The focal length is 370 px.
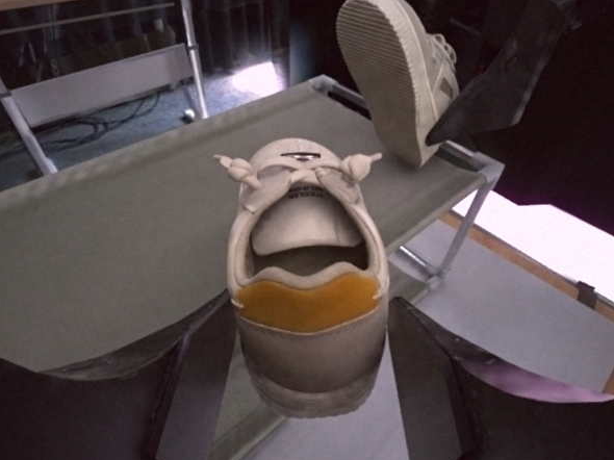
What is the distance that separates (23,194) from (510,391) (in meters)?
0.386

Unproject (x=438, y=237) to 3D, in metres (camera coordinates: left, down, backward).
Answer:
(-0.201, 0.012, -0.563)

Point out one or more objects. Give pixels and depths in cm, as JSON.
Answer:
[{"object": "beige sneaker", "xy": [316, 212], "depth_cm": 15.3}]

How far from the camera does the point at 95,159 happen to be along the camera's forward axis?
351 millimetres

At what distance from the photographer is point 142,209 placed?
1.032 feet

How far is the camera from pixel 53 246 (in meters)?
0.283

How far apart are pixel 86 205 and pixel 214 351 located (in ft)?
0.869

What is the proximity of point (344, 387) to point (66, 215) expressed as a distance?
290 millimetres

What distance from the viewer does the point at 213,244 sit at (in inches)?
11.43

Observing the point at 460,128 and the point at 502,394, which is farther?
the point at 460,128

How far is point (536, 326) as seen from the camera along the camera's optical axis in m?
0.462

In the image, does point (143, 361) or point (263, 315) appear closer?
point (143, 361)

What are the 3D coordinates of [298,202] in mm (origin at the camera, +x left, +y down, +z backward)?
(4, -12, -158)

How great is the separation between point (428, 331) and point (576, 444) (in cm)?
5.6

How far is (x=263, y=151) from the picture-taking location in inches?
8.31

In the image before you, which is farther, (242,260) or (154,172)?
(154,172)

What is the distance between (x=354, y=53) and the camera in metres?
0.285

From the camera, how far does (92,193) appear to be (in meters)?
0.327
